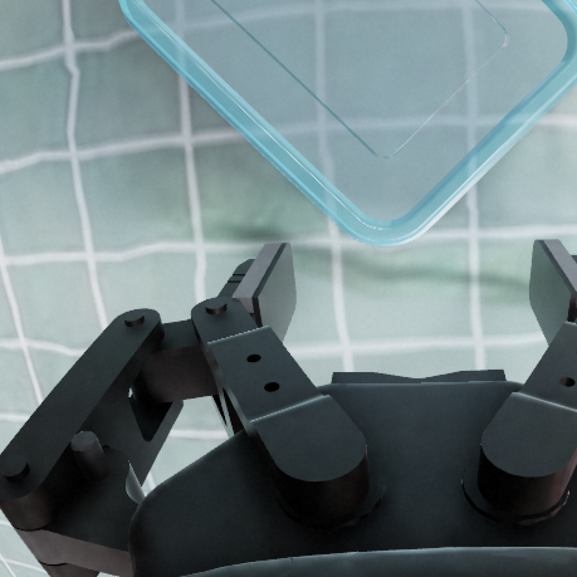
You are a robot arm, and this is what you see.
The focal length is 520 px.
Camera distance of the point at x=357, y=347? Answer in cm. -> I'd estimate 18.7 cm.
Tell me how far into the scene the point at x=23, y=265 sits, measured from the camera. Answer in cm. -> Approximately 20.4 cm.
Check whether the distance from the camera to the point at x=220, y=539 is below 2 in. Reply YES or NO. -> NO
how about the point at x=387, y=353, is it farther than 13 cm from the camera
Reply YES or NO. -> YES
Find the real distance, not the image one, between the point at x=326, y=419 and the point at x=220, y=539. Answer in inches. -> Around 0.9 in.
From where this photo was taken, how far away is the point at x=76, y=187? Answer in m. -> Depth: 0.187 m.
